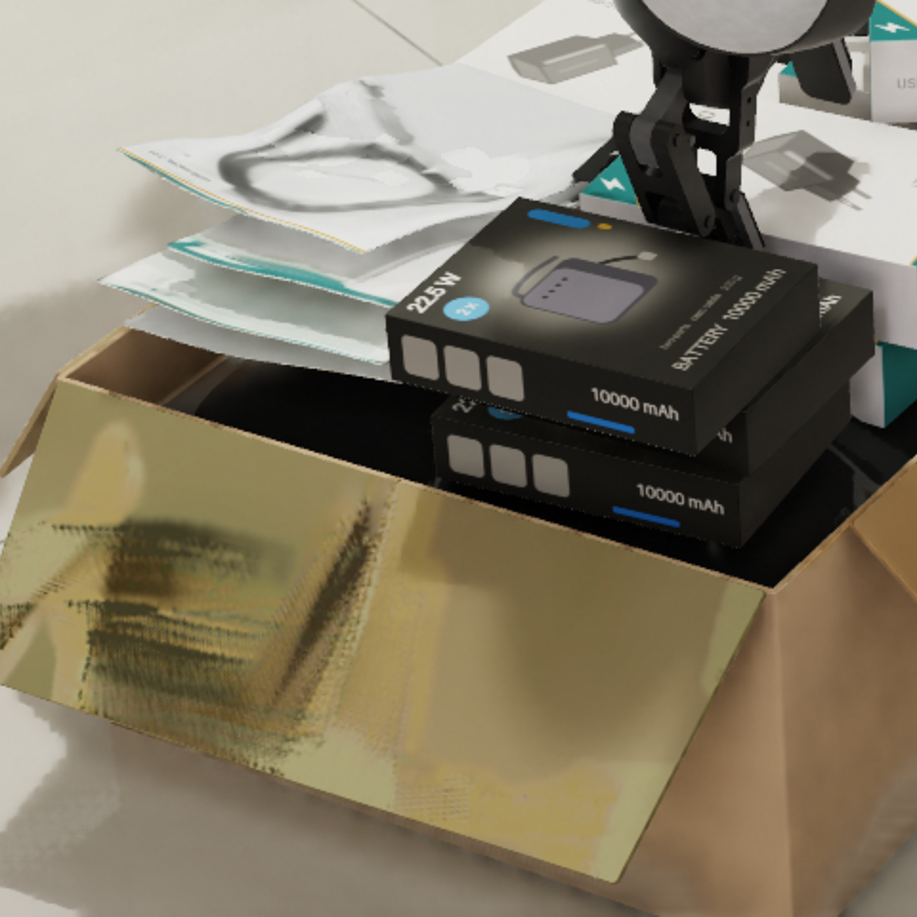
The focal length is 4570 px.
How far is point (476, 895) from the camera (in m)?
1.805
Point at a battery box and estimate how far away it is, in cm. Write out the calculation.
Location: (545, 289)
Edges: (420, 283), (784, 366)
Apparent size = √((784 − 420)² + (366 − 283)²) = 373 px
True size ≈ 14.0 cm
Distance from the camera = focal length × true size ÷ apparent size = 4570 × 14.0 ÷ 373 = 171.5 cm
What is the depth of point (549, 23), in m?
2.019
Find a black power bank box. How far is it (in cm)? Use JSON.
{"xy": [675, 499], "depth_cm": 169.8}
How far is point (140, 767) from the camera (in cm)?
189.3
